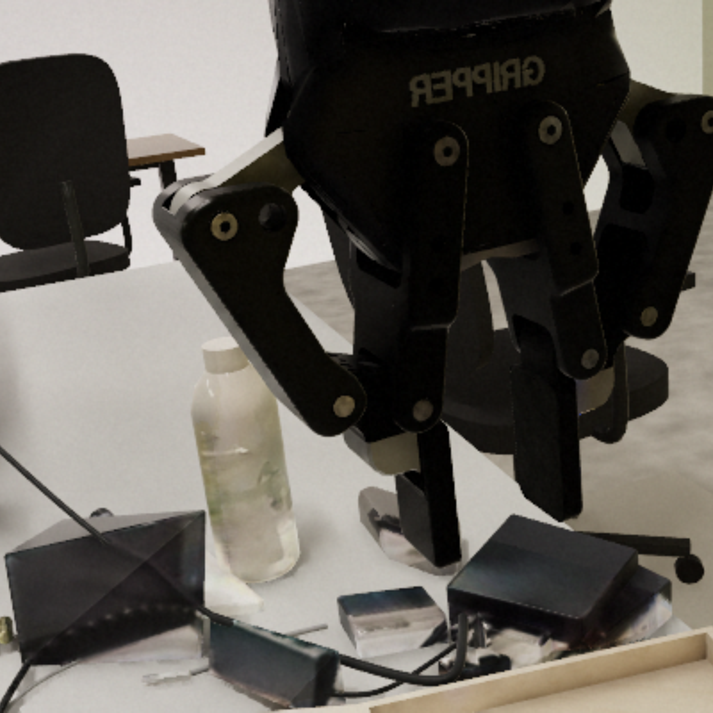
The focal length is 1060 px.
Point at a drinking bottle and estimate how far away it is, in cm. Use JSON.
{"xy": [262, 553], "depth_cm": 89.0}
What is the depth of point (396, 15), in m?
0.194
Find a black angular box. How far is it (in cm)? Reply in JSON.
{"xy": [54, 601], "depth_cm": 82.6}
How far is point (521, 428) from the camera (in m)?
0.276
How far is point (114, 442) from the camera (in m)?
1.239
